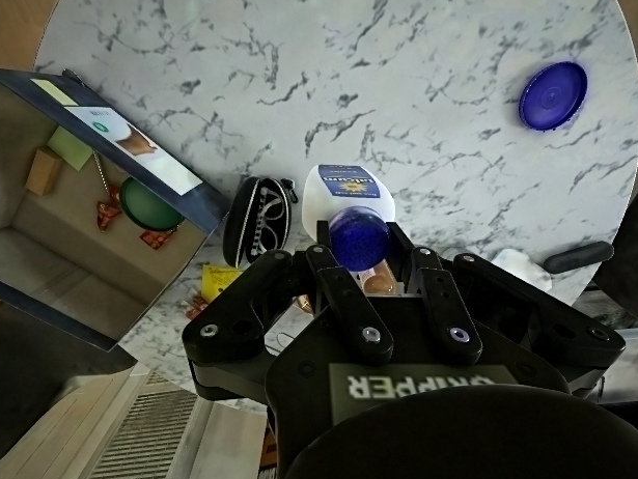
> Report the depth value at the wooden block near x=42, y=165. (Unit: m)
It's 0.387m away.
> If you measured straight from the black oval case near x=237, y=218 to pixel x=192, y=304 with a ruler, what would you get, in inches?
My estimate is 11.2in.
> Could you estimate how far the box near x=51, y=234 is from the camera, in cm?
The box near x=51, y=234 sits about 45.7cm away.
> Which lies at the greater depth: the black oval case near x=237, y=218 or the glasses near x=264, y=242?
The glasses, it's more distant.
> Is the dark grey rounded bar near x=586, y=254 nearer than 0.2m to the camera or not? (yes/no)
no
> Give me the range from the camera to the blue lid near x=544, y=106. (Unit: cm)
It's 37.6cm away.
